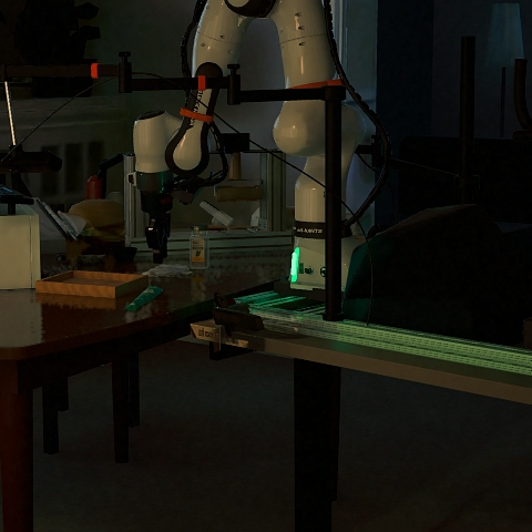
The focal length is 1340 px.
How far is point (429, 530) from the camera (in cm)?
365.4
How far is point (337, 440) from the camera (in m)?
3.869
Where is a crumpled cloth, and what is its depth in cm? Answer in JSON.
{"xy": [157, 270], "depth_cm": 323.5}
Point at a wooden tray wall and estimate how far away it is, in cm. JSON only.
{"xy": [74, 290], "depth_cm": 297.6}
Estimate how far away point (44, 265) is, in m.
3.399
